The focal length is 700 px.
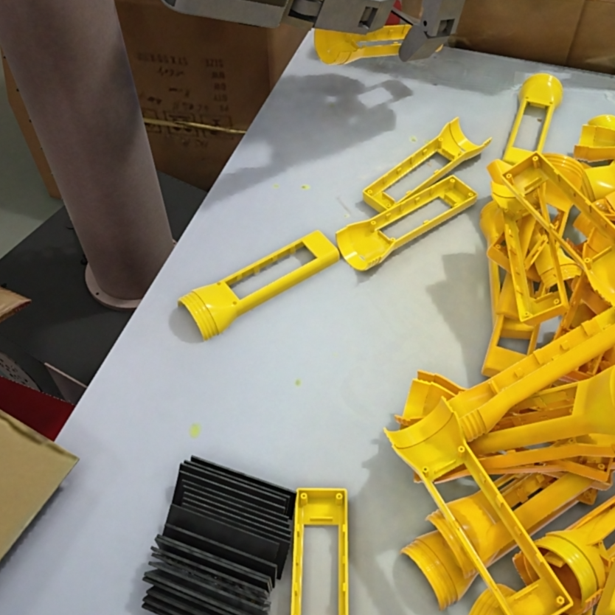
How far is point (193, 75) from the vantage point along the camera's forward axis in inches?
55.59

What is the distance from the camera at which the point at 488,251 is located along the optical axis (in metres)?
0.637

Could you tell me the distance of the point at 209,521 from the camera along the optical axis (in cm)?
53.2

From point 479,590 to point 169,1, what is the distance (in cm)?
51.9

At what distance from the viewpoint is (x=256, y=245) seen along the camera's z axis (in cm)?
72.9

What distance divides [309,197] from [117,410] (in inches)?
12.21

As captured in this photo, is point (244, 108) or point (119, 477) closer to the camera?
point (119, 477)

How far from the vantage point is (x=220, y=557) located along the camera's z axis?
0.519m

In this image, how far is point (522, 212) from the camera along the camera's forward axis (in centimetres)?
64.2

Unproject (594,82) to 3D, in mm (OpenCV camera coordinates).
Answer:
(368, -289, 891)

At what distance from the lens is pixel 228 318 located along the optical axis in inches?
25.98

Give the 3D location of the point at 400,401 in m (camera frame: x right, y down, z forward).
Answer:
(0.082, 0.083, 0.614)

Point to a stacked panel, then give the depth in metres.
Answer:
[255,492], 0.541 metres

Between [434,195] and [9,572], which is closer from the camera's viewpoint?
[9,572]

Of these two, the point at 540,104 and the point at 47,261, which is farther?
the point at 47,261

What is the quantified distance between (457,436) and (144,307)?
1.091 feet

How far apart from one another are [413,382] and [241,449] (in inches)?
6.10

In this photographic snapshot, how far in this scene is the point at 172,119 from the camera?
58.38 inches
